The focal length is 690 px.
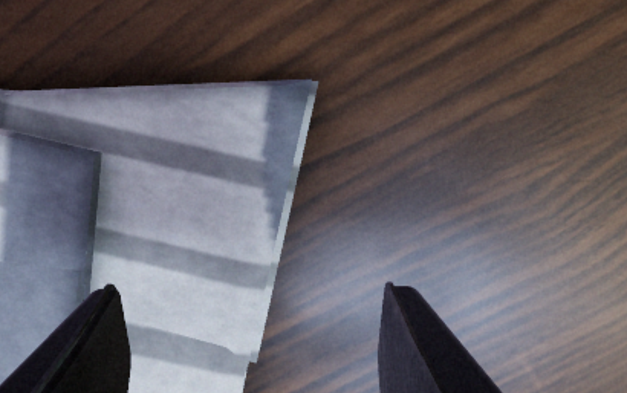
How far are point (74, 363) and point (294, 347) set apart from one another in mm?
124

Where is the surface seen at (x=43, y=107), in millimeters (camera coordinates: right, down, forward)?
(-68, -22, 169)

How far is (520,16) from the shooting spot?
0.170m

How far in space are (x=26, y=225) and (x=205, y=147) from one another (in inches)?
1.96

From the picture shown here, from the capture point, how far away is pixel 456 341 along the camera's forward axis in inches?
2.90

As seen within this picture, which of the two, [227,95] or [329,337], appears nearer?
[227,95]

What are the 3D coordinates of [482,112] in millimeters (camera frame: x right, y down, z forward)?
(42, -21, 175)

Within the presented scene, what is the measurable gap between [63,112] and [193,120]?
33 mm

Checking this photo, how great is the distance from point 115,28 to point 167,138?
0.108 ft

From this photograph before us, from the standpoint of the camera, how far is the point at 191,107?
16.8cm

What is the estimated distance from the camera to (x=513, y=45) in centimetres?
17.1

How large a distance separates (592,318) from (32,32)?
16.4 cm

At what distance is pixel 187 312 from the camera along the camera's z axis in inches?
7.02

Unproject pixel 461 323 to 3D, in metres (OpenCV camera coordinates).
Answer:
(0.039, 0.034, 0.185)

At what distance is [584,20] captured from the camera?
16.9 centimetres

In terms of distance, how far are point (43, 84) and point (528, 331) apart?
0.472ft

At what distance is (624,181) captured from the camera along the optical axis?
6.94 inches

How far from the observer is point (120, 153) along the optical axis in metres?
0.171

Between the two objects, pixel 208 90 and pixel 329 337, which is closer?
pixel 208 90

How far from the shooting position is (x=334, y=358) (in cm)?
18.9
